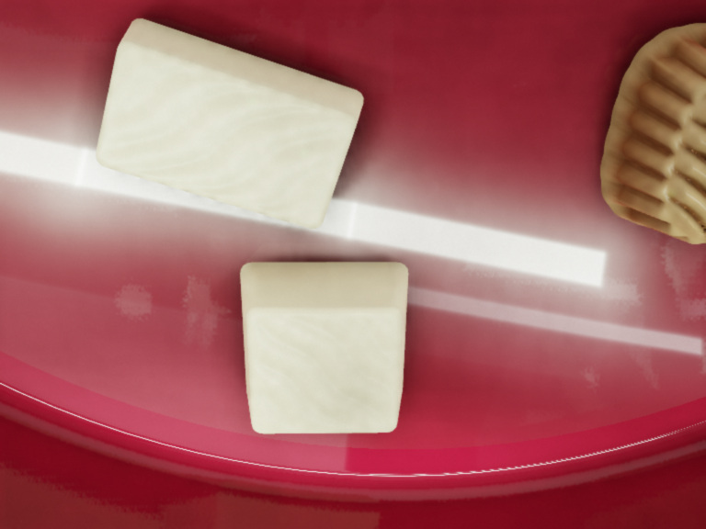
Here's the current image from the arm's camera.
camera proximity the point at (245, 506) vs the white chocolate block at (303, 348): the white chocolate block at (303, 348)
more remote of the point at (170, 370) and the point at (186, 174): the point at (170, 370)
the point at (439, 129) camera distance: 11.6 centimeters
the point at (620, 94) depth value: 11.4 centimeters
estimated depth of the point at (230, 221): 12.2 centimeters
